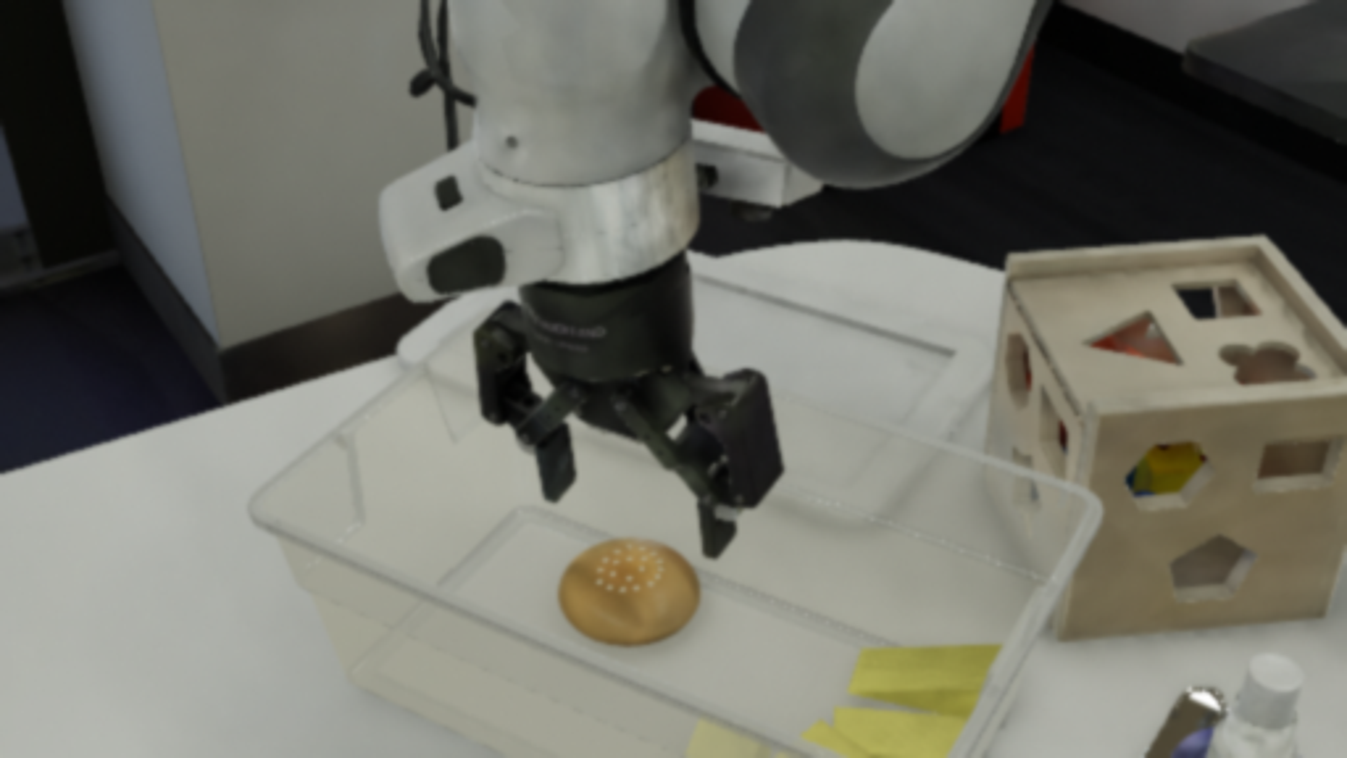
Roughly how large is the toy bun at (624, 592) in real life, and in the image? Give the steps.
Physical size ≈ 7.1 cm
Opposite edges: (557, 592), (699, 592)
Size in the image = 699 - 557 = 142 px
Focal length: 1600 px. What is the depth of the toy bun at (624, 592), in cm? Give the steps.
Distance from the camera = focal length × physical size / size in the image = 1600 × 7.1 / 142 = 80.0 cm
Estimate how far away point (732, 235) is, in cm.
262.5
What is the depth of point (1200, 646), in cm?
78.4
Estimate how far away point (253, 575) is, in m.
0.84
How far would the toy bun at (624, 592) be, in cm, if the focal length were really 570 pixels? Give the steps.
Distance from the camera = focal length × physical size / size in the image = 570 × 7.1 / 142 = 28.5 cm
